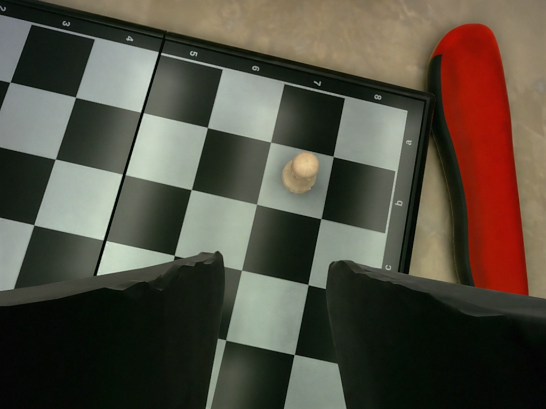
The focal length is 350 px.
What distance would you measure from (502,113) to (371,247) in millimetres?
103

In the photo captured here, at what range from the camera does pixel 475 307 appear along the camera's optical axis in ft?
0.107

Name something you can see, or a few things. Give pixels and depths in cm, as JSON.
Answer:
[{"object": "red utility knife", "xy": [482, 242], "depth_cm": 17.4}, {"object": "light chess pawn", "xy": [300, 176], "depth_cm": 14.3}]

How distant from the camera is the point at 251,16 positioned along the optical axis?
19.8 cm

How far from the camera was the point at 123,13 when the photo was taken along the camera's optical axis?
194mm

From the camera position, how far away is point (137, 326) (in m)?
0.037

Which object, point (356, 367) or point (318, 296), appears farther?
point (318, 296)

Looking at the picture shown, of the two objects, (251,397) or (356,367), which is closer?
(356,367)

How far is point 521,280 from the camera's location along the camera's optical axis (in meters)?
0.173

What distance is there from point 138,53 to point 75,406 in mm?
181

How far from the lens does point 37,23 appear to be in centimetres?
17.2

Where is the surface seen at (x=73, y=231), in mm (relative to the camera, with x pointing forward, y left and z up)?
(159, 91, -13)

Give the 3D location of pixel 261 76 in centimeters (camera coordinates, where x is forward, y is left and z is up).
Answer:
(17.5, 0.6, 6.4)

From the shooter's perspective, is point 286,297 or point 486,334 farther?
point 286,297

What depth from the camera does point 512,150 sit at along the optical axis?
0.601 feet

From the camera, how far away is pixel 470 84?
7.27 inches

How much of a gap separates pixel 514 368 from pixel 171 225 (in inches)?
5.94

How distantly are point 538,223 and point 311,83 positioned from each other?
147 millimetres
